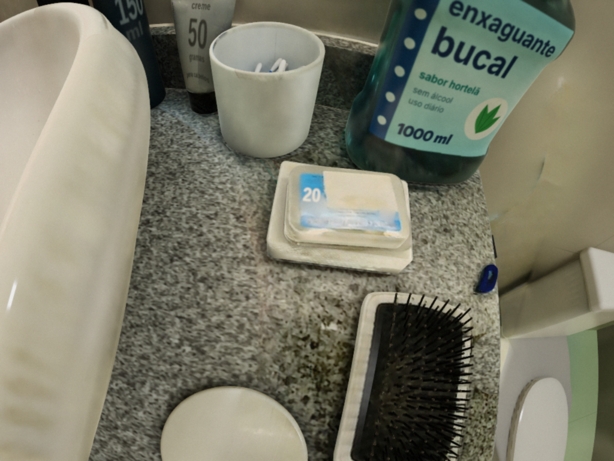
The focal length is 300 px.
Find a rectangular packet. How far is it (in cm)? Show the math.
Location: (372, 212)
Edge pixels: (286, 202), (407, 210)
Size in pixels = sqrt((407 - 286)^2 + (210 - 202)^2) = 121 px
Physical size ≈ 7.7 cm
Distance = focal length * physical size / size in pixels = 300 * 7.7 / 121 = 19.1 cm
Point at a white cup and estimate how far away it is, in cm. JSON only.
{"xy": [258, 125], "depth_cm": 20.5}
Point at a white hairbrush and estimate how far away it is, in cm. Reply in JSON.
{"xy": [403, 348], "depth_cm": 16.6}
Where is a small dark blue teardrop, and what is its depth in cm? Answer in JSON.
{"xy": [482, 287], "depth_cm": 20.3}
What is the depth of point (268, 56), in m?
0.231
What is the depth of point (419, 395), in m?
0.151
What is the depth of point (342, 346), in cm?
18.0
